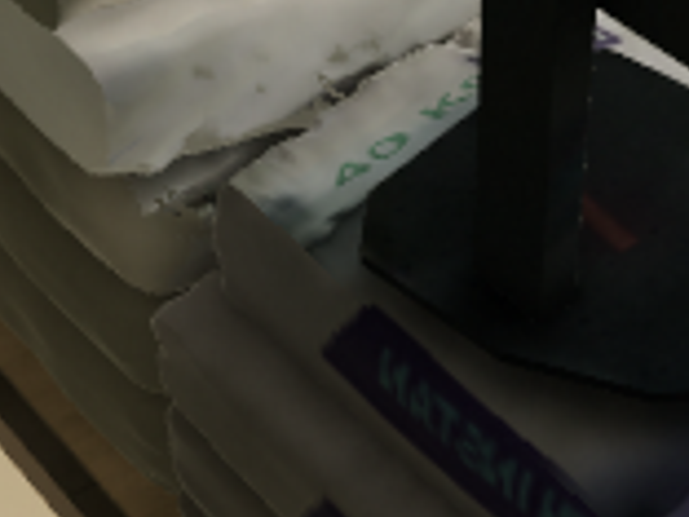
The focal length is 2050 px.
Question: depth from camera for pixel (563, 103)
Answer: 105 cm

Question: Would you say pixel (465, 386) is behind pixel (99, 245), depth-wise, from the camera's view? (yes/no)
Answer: no

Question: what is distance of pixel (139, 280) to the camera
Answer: 139 cm

